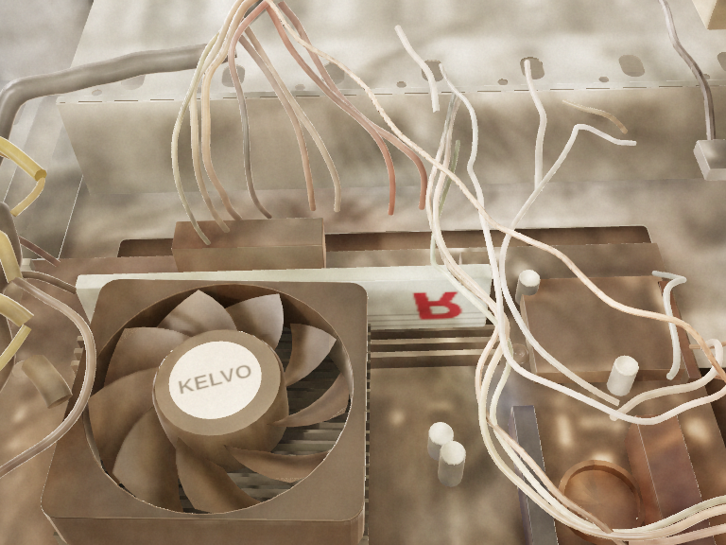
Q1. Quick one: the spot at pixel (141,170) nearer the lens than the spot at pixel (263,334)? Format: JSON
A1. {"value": false}

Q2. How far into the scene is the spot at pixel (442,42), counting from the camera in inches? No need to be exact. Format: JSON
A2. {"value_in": 13}

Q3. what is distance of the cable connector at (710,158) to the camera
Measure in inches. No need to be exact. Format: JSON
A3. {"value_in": 10}

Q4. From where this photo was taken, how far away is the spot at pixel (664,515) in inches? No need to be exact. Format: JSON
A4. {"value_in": 9}

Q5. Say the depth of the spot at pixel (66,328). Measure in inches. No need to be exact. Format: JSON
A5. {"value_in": 11}

